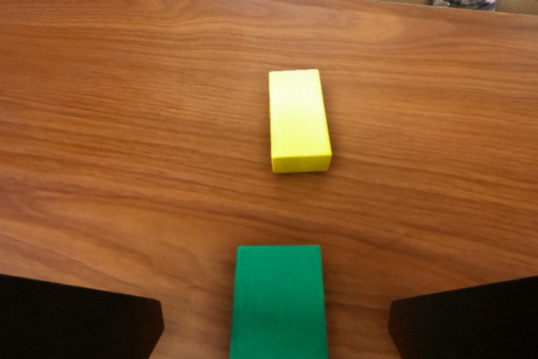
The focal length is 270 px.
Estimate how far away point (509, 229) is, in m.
0.123
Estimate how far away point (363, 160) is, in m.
0.142
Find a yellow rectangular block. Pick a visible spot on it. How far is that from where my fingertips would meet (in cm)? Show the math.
Where the fingertips would meet: at (275, 313), depth ≈ 8.9 cm
Yellow rectangular block: at (297, 129), depth ≈ 13.3 cm
Forward = object depth − fingertip depth = 13.3 − 8.9 = 4.4 cm
Right of the fingertips ≈ 1.0 cm
Down from the fingertips ≈ -7.2 cm
Total distance = √(forward² + right² + down²) = √(4.4² + 1.0² + (-7.2)²) = 8.5 cm
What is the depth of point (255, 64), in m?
0.179
